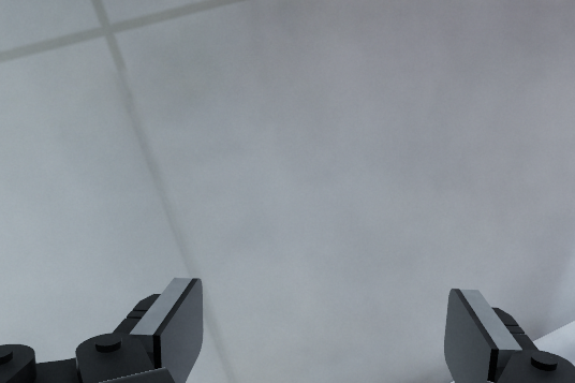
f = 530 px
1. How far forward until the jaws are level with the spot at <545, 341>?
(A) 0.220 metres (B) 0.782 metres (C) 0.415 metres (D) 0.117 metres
(A)
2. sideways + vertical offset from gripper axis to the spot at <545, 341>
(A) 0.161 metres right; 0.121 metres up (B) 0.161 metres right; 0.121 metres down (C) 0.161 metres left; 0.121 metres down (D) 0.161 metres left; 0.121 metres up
(B)
